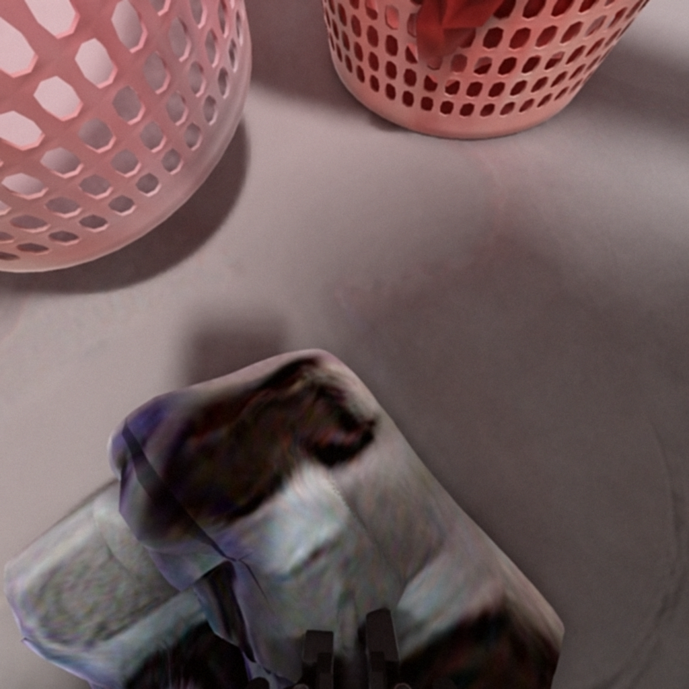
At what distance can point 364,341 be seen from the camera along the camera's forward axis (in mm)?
205

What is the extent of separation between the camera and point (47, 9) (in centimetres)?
18.7

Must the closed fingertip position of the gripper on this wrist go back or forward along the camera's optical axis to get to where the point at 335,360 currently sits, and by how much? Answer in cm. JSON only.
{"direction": "forward", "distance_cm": 4.0}

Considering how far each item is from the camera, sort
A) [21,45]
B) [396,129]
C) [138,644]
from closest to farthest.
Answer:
[138,644]
[21,45]
[396,129]

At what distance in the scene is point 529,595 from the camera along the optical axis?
0.134 metres

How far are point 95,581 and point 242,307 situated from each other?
13.8 cm

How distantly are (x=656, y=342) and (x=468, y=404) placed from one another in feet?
0.375

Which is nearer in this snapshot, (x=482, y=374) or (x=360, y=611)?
(x=360, y=611)

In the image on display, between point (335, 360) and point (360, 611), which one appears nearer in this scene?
point (360, 611)

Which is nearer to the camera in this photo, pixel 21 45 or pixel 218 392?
pixel 218 392

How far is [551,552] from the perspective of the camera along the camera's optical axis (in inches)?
6.67

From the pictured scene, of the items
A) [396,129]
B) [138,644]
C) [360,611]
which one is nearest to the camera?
[360,611]

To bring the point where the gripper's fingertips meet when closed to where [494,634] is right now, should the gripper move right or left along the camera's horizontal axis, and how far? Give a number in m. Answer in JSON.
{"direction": "right", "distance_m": 0.047}

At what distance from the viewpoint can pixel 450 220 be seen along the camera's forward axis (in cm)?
23.2

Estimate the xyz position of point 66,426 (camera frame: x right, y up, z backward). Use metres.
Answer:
(-0.146, -0.043, -0.191)

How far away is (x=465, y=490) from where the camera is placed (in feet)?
0.586

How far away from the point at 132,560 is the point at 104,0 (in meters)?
0.162

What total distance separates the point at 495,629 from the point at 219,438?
110 mm

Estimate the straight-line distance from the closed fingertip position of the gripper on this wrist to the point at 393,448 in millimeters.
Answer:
60

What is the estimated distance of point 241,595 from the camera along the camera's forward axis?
0.113 meters

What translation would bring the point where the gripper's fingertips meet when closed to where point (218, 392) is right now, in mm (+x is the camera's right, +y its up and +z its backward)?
(-48, 75, -10)

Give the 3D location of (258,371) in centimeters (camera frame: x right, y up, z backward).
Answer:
(-3.5, -1.1, -14.8)

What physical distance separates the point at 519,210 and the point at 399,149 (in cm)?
9.1

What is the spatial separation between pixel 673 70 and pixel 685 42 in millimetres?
38

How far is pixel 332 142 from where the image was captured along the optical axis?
25.5 cm

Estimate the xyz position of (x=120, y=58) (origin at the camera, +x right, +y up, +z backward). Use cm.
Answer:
(-6.1, 7.8, -10.0)

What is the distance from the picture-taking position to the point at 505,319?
0.685 ft
